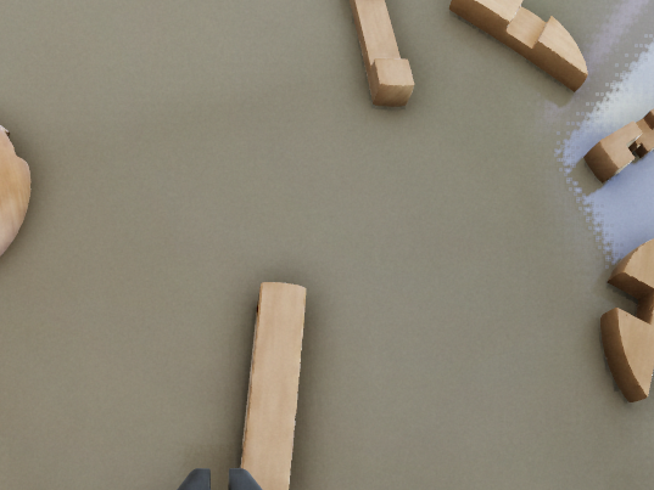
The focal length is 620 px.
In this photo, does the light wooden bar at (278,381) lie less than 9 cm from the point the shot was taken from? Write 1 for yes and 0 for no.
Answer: 0
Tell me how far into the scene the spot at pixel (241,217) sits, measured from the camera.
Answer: About 16.7 cm.
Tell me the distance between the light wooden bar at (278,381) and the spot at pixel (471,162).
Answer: About 9.4 cm.
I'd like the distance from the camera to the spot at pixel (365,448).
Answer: About 14.9 cm.
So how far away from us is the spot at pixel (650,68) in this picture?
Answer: About 22.6 cm.
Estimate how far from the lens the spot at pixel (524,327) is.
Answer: About 17.0 cm.
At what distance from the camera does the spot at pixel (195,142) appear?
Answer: About 17.3 cm.
